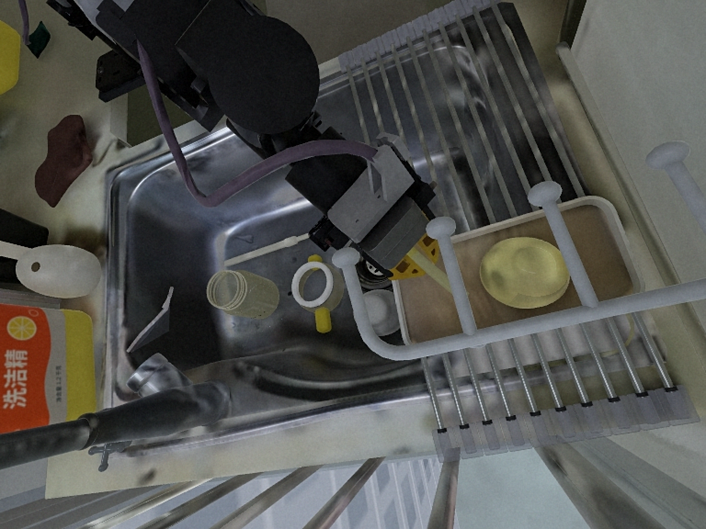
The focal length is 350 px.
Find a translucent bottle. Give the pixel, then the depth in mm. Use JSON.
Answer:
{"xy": [240, 292], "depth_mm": 529}

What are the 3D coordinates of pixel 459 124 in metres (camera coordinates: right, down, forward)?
(0.114, -0.151, 0.377)

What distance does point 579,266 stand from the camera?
0.134 metres

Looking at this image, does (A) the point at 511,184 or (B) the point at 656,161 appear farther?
(A) the point at 511,184

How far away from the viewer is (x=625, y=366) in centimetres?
28.3

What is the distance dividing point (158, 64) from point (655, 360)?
42.5 centimetres

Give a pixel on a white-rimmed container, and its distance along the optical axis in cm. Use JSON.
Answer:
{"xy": [324, 327], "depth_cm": 56.7}

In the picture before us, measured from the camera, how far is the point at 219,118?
0.919 feet

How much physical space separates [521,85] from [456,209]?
21.7cm

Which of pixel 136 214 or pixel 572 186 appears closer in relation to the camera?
pixel 572 186

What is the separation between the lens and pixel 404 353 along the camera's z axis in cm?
14.8

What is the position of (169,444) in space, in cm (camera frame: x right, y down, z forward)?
(-21.0, 20.6, 40.0)

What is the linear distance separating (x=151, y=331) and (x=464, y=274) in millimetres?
307

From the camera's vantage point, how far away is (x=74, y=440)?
253mm

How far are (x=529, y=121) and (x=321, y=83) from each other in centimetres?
25.9

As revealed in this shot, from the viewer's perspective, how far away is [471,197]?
1.841 feet

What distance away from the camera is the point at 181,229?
24.29 inches

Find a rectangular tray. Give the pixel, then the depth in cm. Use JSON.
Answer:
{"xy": [425, 306], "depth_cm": 33.1}

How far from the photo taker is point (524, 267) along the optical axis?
266 millimetres

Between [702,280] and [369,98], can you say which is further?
[369,98]

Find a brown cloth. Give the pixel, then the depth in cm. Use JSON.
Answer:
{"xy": [68, 138], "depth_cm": 57.9}
